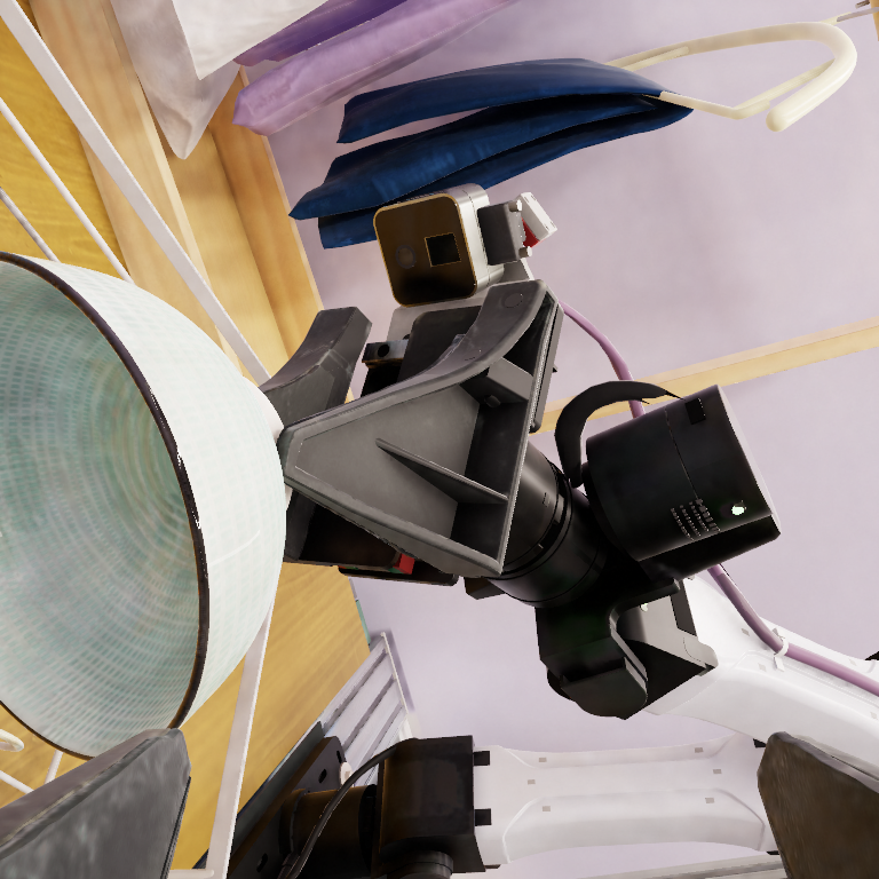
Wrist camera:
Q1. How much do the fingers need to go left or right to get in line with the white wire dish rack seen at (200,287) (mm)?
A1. 140 mm to the left

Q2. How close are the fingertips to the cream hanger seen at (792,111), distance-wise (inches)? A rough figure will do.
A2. 15 in

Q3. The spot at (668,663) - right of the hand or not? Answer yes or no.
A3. Yes

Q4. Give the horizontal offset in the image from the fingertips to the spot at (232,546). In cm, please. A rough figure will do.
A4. 4 cm to the left

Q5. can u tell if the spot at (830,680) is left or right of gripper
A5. Right

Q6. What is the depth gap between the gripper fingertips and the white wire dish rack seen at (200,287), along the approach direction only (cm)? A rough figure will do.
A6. 36 cm

